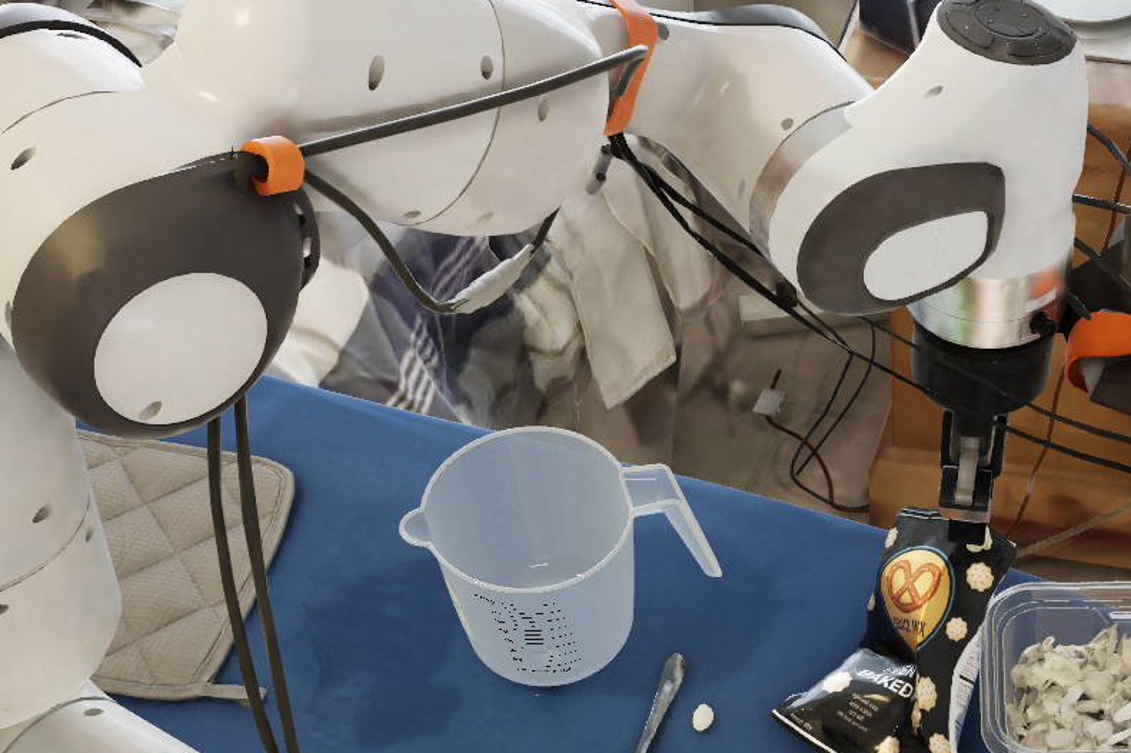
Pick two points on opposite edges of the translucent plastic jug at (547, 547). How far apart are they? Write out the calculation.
True size ≈ 15.6 cm
Edge pixels: (455, 607), (670, 469)
Apparent size = √((670 − 455)² + (607 − 469)²) = 255 px
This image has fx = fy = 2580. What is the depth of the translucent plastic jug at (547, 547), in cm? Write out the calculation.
Distance from the camera = focal length × true size ÷ apparent size = 2580 × 15.6 ÷ 255 = 157.8 cm
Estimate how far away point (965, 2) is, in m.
1.252
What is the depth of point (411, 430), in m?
1.793
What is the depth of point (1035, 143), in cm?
124.8
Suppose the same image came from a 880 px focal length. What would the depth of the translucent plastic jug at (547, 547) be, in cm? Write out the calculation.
Distance from the camera = focal length × true size ÷ apparent size = 880 × 15.6 ÷ 255 = 53.8 cm
